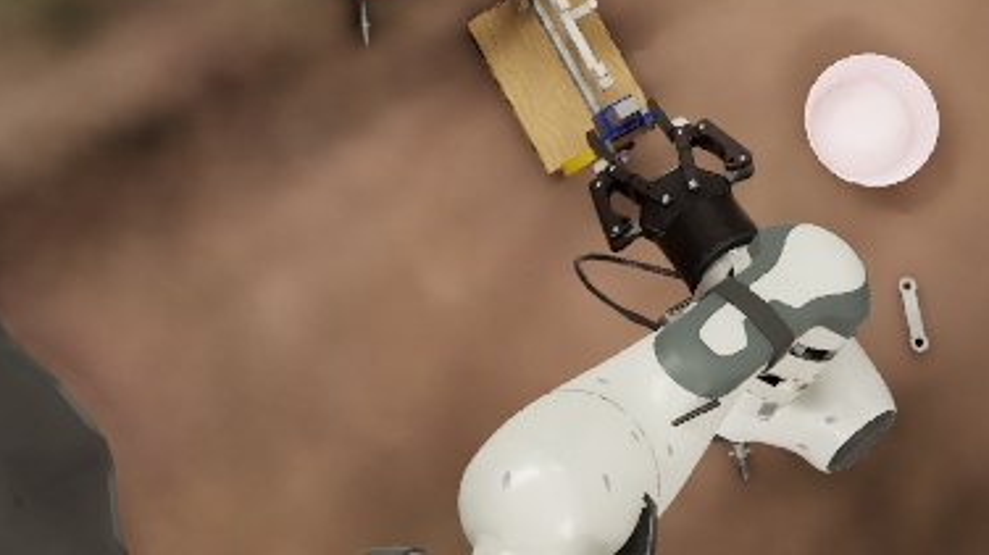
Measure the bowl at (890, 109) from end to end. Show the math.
Real size ≈ 11.8 cm
Edge pixels: (805, 120), (938, 120)
Size in the image = 938 − 805 = 133 px
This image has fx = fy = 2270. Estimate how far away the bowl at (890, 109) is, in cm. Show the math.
Distance = focal length × real size ÷ size in the image = 2270 × 11.8 ÷ 133 = 201.4 cm
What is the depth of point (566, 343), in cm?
205.3
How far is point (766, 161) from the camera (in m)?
2.087
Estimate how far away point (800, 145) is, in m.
2.090
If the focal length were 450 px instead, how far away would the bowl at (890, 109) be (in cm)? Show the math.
Distance = focal length × real size ÷ size in the image = 450 × 11.8 ÷ 133 = 39.9 cm
